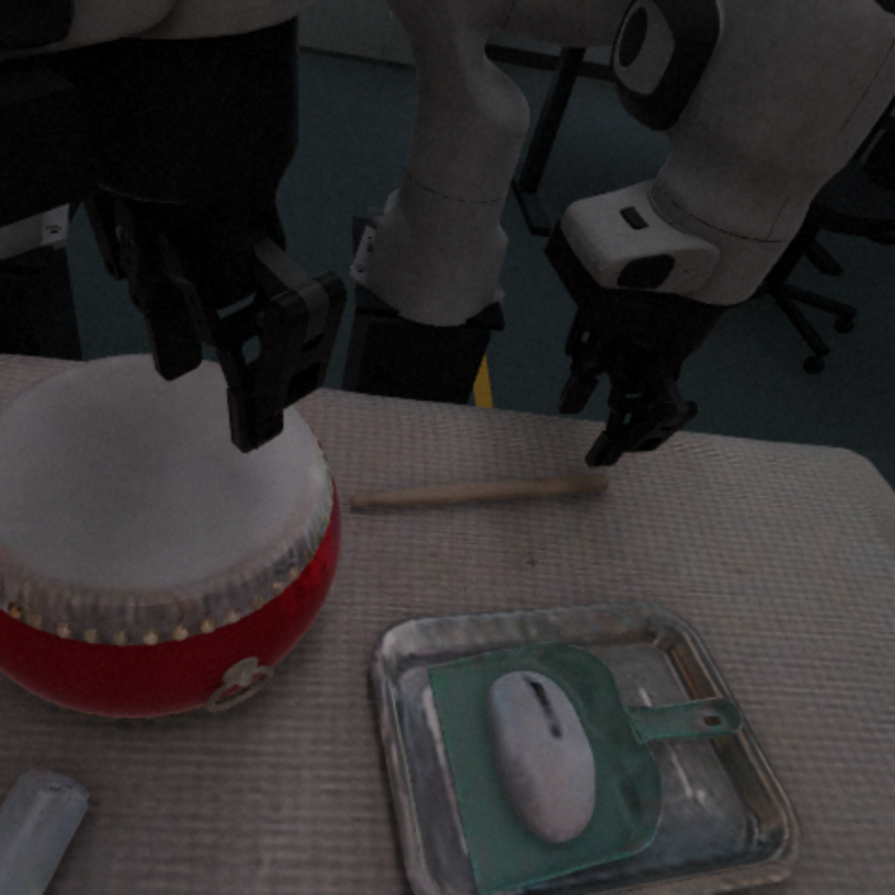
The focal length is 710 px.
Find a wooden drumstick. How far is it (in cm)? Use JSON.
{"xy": [537, 485], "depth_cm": 62.2}
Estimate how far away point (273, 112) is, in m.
0.206
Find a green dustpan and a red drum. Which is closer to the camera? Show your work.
Green dustpan: pixel (593, 700), depth ≈ 49.3 cm
Red drum: pixel (187, 543), depth ≈ 37.8 cm
Comparison: 37.8 < 49.3
Answer: red drum
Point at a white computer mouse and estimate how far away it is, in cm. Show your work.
Location: (536, 772)
Opposite edges: (496, 770), (586, 740)
Span in the image = √((586 - 496)² + (770 - 740)²) = 95 px
Real span ≈ 5.9 cm
Depth = focal length · real span / span in the image = 710 · 5.9 / 95 = 44.1 cm
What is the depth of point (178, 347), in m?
0.325
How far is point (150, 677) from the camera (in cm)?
36.8
